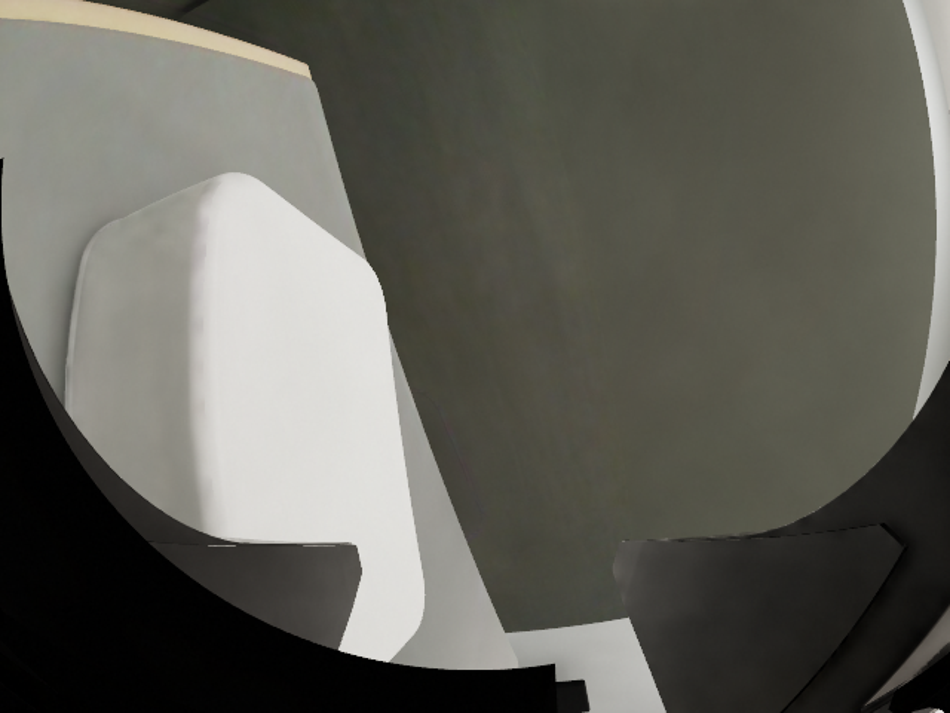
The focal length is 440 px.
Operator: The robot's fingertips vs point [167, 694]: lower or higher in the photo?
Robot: Higher
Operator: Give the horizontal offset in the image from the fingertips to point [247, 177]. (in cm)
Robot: Left by 11 cm
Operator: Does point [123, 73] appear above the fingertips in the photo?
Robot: Yes
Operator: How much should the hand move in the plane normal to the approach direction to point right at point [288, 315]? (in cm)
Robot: Left by 9 cm, up by 4 cm
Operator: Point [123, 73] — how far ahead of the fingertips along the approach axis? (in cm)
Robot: 14 cm
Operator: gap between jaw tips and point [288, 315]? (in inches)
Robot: 6 in
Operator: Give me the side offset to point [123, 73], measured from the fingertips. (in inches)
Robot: Left by 9 in
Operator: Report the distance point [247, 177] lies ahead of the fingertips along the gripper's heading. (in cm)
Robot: 10 cm
